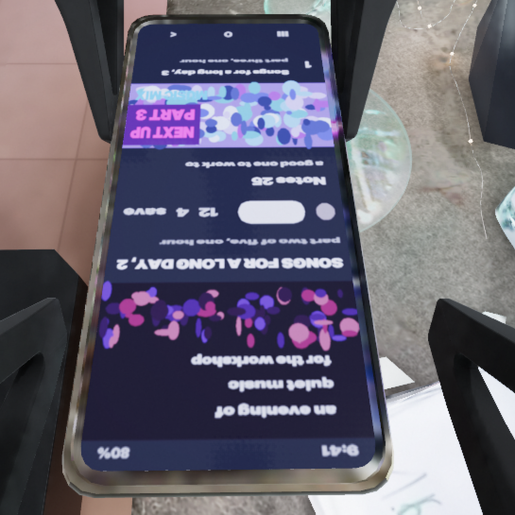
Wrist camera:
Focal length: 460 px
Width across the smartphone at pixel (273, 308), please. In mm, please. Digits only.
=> 72
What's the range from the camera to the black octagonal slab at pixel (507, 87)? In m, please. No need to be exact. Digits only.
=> 0.40
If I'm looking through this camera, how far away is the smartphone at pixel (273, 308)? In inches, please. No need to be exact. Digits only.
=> 5
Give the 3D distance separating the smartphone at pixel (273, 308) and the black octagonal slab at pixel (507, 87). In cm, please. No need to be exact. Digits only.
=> 39
